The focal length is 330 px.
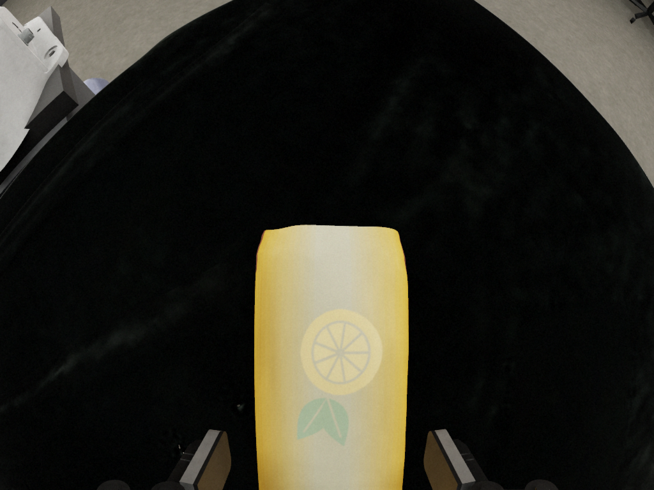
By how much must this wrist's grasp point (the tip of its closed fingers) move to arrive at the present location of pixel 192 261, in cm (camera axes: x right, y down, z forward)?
(-7.5, -7.8, 4.8)

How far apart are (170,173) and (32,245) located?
5.13 inches

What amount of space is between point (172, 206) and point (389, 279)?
13.7 centimetres

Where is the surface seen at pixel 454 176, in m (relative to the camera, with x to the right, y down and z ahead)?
(0.077, -0.041, 0.184)

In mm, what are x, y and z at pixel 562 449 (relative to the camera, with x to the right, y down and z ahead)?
(156, 136, 148)

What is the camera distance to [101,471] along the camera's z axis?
144 mm

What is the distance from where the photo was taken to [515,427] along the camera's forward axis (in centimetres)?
15.3

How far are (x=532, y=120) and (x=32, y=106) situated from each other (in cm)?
39.2

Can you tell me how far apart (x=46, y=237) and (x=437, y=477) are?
273 mm

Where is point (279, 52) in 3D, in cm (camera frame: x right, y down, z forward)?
(-3.4, -13.7, 20.4)

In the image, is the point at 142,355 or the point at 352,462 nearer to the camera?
the point at 352,462

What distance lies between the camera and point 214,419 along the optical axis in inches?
6.12

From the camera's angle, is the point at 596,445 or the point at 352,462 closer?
the point at 352,462

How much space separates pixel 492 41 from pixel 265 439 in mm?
307

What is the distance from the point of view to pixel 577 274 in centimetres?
17.2

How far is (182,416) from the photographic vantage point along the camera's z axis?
155 mm

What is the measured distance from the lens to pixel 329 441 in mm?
100

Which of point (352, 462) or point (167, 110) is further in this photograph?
point (167, 110)

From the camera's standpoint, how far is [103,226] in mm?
178

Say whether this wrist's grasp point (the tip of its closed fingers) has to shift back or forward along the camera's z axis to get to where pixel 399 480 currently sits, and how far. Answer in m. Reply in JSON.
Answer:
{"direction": "back", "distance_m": 0.023}

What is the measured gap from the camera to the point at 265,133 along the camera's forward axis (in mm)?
190

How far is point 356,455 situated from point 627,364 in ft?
0.720

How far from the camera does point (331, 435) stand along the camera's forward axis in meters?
0.101

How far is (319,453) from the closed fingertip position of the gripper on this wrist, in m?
0.029

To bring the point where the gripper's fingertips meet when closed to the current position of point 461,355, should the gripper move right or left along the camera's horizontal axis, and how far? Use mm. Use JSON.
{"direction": "right", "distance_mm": 74}
